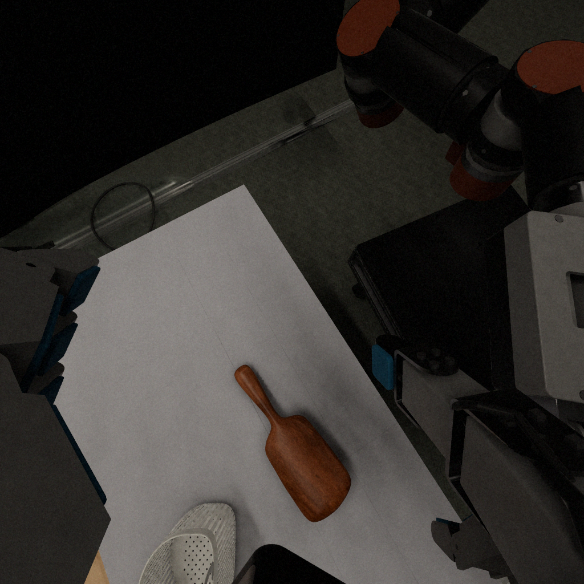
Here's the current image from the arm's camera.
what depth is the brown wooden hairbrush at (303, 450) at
approx. 36.8 centimeters
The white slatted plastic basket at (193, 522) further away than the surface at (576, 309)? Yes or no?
yes
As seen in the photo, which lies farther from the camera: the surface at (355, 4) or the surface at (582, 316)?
the surface at (355, 4)
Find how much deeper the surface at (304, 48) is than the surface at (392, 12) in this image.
approx. 93.0 centimeters
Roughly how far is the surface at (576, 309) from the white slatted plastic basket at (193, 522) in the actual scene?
approx. 52.5 centimeters
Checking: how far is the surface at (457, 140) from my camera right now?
approx. 29.1 centimeters
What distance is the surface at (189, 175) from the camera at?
approx. 124.7 centimeters
